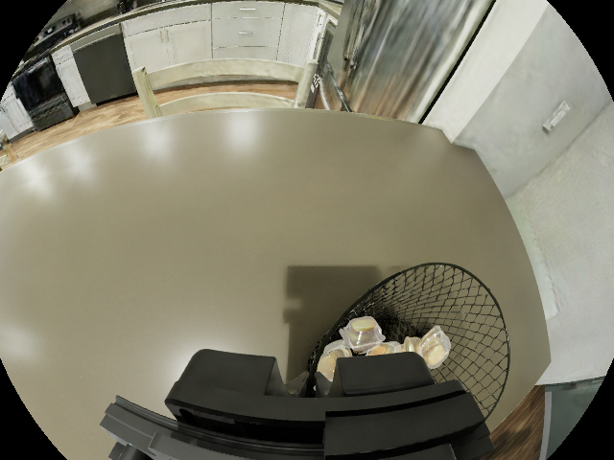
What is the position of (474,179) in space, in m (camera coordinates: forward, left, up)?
(0.414, -0.379, 0.114)

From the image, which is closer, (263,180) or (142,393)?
(142,393)

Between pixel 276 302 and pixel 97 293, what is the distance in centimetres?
22.7

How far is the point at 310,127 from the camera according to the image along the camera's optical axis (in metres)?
0.370

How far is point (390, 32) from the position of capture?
18.59 inches

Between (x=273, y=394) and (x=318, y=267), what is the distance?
0.722 feet

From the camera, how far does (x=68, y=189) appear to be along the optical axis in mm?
231

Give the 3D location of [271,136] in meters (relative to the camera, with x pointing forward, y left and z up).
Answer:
(0.343, 0.058, 0.150)

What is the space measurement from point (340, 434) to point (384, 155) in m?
0.405

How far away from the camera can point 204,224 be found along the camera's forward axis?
257mm

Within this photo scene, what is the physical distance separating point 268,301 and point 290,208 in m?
0.119

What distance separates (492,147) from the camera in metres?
0.474

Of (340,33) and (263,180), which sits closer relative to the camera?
(263,180)

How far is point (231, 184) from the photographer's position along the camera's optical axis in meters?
0.289

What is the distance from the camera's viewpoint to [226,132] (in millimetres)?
332

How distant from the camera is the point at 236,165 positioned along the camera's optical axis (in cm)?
30.5

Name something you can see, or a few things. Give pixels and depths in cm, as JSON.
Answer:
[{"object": "black mesh bin", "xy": [310, 383], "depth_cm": 10.6}, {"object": "wooden chair", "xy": [226, 100], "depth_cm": 52.3}]

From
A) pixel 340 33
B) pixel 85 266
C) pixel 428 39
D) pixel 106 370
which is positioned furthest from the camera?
pixel 340 33
